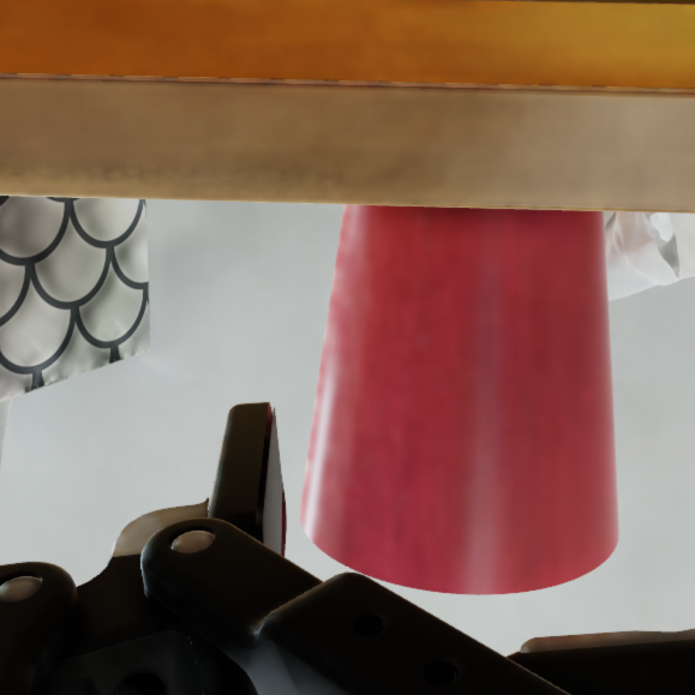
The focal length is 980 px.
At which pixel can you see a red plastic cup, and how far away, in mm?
[432,486], 203 mm

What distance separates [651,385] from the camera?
71.9 centimetres

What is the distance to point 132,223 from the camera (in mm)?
514

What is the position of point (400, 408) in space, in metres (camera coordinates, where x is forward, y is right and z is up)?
(0.203, 0.011, -0.013)

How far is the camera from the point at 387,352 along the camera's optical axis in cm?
20.4

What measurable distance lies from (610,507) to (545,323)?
5.0 centimetres

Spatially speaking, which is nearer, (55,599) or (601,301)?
(55,599)

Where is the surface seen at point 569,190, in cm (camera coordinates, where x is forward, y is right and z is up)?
(17.8, 4.0, 2.9)

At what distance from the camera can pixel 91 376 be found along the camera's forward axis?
712mm

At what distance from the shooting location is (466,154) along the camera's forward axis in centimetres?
17.7

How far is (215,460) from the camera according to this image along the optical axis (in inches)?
28.70

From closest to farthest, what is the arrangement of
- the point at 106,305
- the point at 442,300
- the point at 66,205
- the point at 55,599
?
the point at 55,599
the point at 442,300
the point at 66,205
the point at 106,305

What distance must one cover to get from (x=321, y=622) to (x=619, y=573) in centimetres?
71.5

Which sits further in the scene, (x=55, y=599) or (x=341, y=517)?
(x=341, y=517)

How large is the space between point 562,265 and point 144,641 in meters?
0.12

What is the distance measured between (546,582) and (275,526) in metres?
0.09

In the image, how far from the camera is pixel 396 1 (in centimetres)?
19.6

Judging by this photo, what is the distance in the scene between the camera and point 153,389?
0.71 metres
